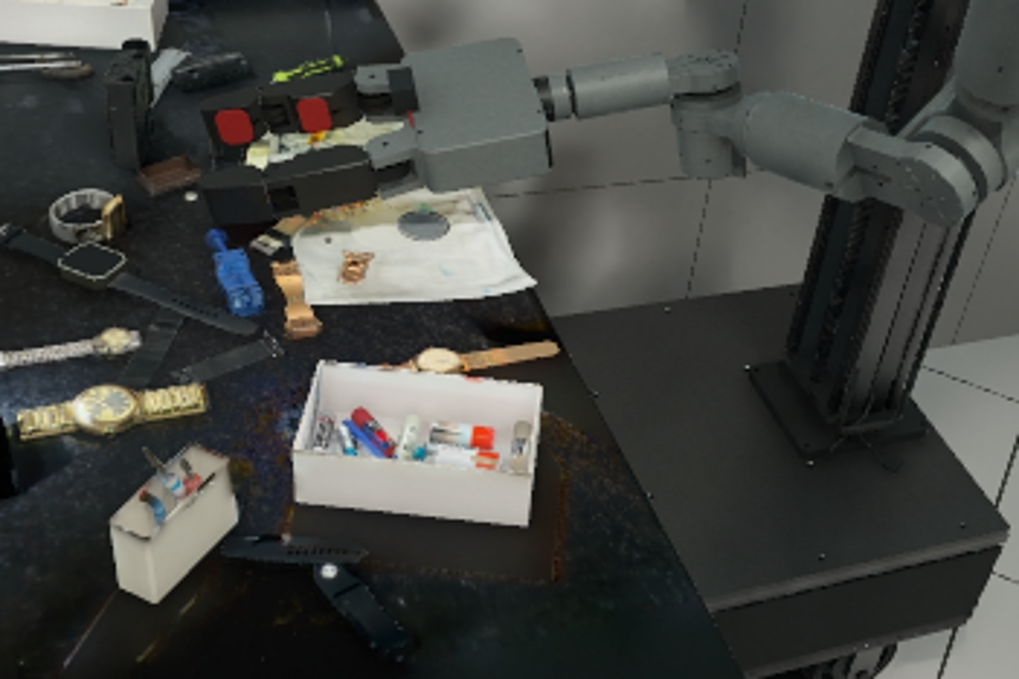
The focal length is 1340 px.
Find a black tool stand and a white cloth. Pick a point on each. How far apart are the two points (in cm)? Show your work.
Black tool stand: at (132, 105), depth ≈ 121.8 cm
White cloth: at (477, 271), depth ≈ 121.0 cm
Offset across the image ≈ 34.9 cm
Depth offset = 121.8 - 121.0 = 0.8 cm
Total distance = √(offset across the image² + depth offset²) = √(34.9² + 0.8²) = 34.9 cm
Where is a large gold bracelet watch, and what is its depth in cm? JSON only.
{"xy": [114, 401], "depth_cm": 101.1}
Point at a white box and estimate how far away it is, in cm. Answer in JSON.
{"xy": [103, 27], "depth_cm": 139.7}
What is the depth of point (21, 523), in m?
0.927
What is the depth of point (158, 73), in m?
1.376
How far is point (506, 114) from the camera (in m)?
1.175
